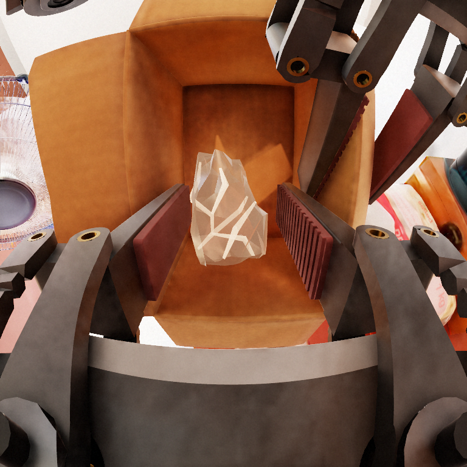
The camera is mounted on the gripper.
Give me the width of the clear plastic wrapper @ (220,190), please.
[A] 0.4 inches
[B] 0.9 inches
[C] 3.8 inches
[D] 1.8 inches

D

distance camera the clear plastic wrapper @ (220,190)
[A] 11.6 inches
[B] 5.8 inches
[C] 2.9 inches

B

